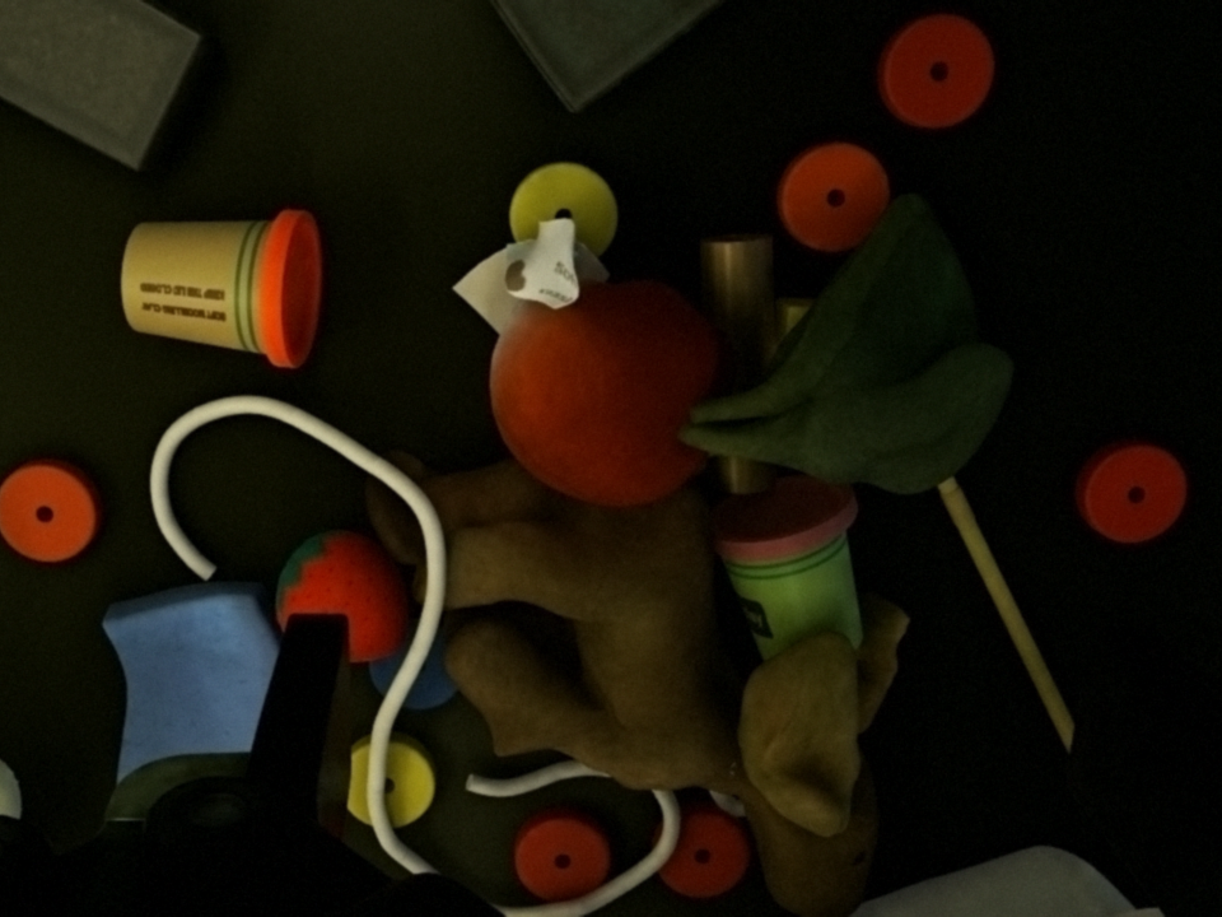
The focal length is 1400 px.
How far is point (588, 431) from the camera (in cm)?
43.6
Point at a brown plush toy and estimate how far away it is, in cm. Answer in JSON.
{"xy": [632, 617], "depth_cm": 46.2}
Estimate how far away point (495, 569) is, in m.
0.475
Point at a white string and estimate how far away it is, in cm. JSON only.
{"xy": [401, 484], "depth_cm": 47.7}
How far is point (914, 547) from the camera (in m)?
0.520
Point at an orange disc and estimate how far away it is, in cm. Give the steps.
Pixel: (29, 540)
Edges: (12, 473), (85, 546)
Size in the image = √((85 − 12)² + (546 − 473)²) = 103 px
Real size ≈ 3.7 cm
Distance from the camera = focal length × real size / size in the image = 1400 × 3.7 / 103 = 50.3 cm
